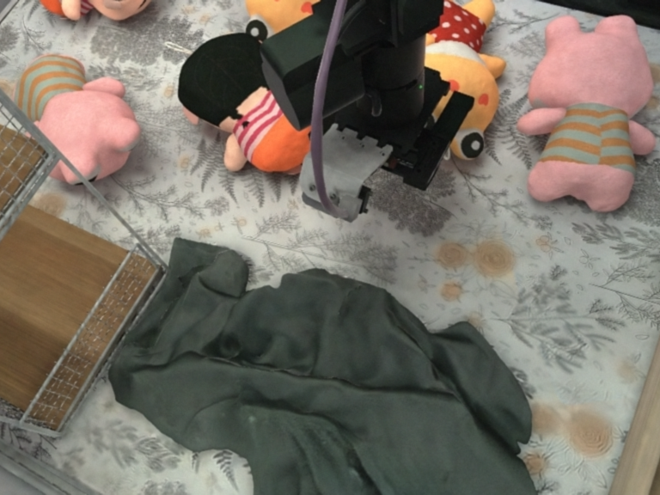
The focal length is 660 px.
**Question:** Can you tell how far the pink stuffed toy @ (584, 68) is from the camera (mm)? Answer in JSON.
**Answer:** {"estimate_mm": 647}

**Question:** Can you tell how far the dark grey crumpled garment @ (202, 362) is from the camera (mm)? Answer in JSON.
**Answer:** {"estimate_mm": 614}

**Question:** Can you tell how far pixel (104, 378) is from the camera (mm)? Answer in JSON.
**Answer:** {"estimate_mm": 660}

**Question:** Can you tell how far pixel (351, 276) is from the camera (mm)? Answer in JSON.
**Answer:** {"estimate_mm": 676}

